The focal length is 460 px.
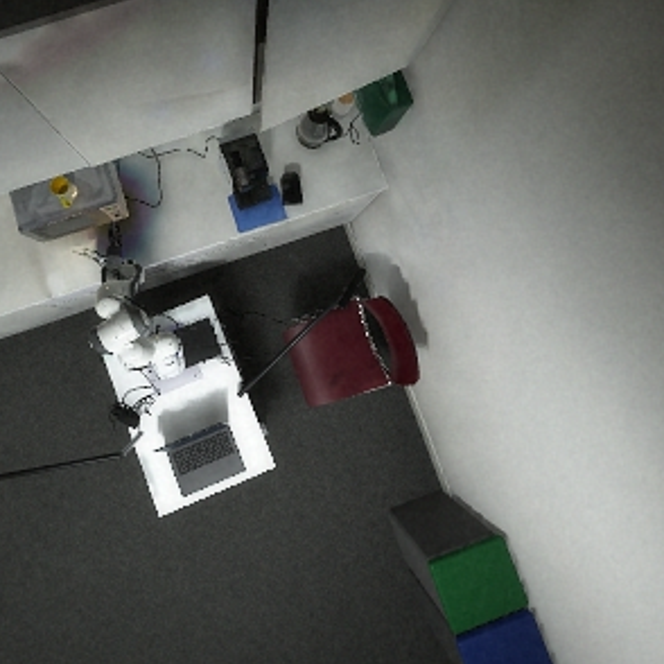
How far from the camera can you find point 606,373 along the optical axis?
146.5 cm

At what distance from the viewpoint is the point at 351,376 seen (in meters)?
2.655

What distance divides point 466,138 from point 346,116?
90.9cm

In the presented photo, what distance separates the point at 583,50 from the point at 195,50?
90.4 centimetres

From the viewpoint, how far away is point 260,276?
307.2 cm

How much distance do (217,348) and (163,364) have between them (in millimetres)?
277

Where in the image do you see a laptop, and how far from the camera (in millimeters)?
(202, 455), 2271 millimeters

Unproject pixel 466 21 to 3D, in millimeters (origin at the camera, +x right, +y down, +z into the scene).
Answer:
(389, -923, 1319)

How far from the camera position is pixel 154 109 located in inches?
48.59

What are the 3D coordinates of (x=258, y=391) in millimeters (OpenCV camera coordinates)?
(-517, 371, 3084)

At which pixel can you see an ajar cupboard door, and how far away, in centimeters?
(369, 28), 121.1 centimeters

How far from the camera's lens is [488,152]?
1.492 m

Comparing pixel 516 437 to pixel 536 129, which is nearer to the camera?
pixel 536 129

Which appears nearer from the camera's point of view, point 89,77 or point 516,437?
point 89,77

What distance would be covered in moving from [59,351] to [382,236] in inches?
85.90

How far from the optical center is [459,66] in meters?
1.434

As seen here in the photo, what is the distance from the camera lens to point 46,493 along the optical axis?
9.278ft

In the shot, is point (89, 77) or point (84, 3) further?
point (89, 77)

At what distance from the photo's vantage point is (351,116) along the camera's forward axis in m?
2.263
